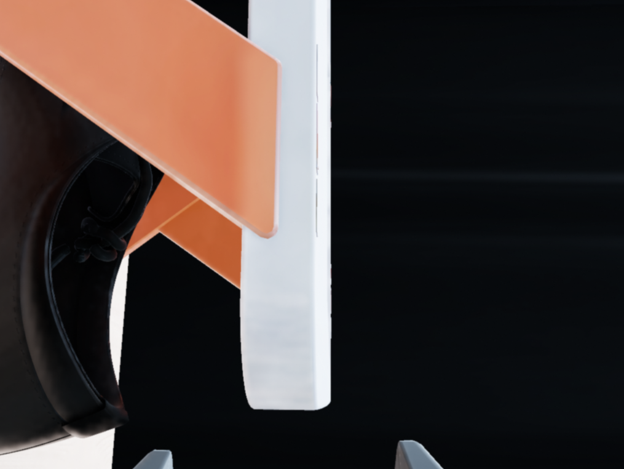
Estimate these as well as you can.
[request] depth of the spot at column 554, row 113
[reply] 1.68 m
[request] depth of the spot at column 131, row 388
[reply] 1.64 m
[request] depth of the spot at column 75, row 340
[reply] 0.27 m
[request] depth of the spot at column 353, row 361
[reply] 1.66 m
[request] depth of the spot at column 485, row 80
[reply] 1.74 m
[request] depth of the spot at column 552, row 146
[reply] 1.71 m
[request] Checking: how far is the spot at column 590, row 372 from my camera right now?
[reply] 1.64 m
